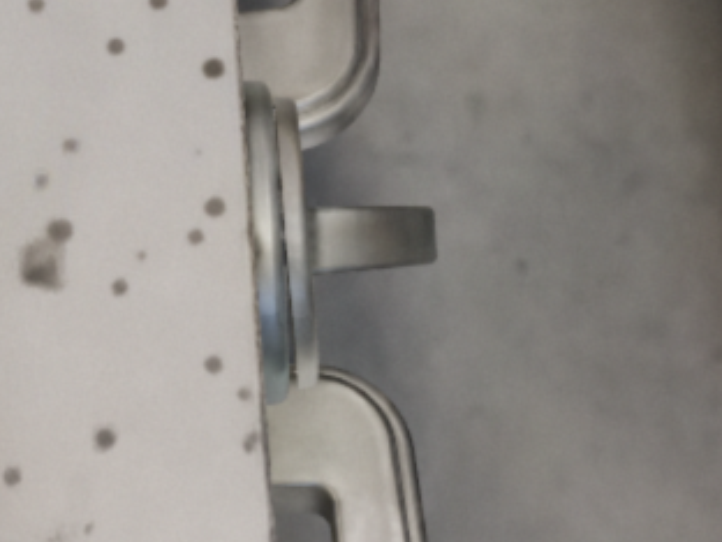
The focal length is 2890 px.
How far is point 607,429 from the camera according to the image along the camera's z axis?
3.329 ft

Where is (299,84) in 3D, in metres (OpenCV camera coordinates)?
(-0.012, -0.037, 0.581)

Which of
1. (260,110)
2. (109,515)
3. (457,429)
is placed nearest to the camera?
(109,515)

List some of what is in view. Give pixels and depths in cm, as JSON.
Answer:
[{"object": "oven knob", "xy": [334, 232], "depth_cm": 46.7}]

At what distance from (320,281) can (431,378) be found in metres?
0.054

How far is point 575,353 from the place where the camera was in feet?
3.361

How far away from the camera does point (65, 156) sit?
43.4cm

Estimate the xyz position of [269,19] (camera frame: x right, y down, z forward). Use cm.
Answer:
(-1.9, -5.1, 58.6)

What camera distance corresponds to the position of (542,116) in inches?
41.60

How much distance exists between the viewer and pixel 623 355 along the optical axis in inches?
40.33

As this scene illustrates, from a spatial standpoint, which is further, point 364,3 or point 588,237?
point 588,237

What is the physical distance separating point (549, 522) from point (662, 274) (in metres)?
0.102

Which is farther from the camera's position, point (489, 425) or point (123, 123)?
point (489, 425)

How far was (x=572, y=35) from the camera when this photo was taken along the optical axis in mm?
1068

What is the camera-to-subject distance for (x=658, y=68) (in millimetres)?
1064

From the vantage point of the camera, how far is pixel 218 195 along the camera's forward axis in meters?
0.432

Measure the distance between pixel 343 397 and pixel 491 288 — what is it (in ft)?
1.568

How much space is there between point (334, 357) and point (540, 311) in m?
0.076
